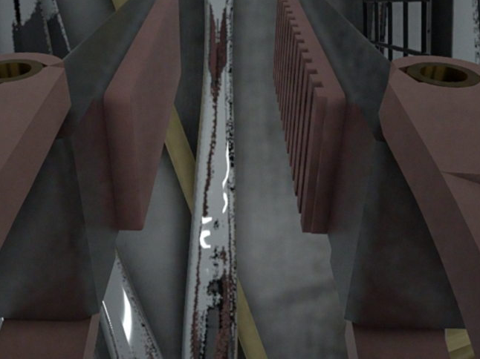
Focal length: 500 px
distance from fingertips to the point at [200, 46]:
2.6 cm
L/R of the point at [338, 330] w.r.t. gripper:
right
fingertip plane to the point at [338, 330]:
1.3 cm
